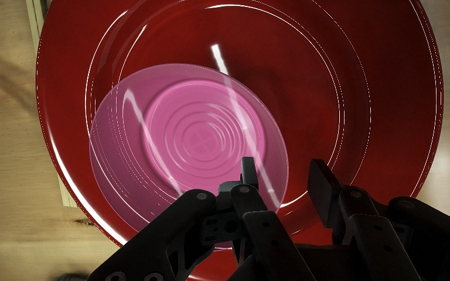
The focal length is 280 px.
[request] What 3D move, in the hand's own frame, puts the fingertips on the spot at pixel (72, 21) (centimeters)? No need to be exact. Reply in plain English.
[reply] Using the gripper's own axes, the move from the fingertips to the spot at pixel (72, 21) is 13 cm left, 8 cm up and 4 cm forward.
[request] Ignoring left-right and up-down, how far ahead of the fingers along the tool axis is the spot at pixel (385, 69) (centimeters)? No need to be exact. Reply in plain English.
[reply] Ignoring sideways offset, the spot at pixel (385, 69) is ahead of the fingertips along the gripper's pointing direction by 1 cm.
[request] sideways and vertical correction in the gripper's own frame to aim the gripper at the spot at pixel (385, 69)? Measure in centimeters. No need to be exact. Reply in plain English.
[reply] In the tool frame, pointing the fingers straight at the spot at pixel (385, 69) calls for a shift of 6 cm right and 6 cm up.
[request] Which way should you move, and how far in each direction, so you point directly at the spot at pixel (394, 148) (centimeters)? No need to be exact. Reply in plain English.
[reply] The end effector points straight at the spot at pixel (394, 148) after shifting 7 cm right and 1 cm up.
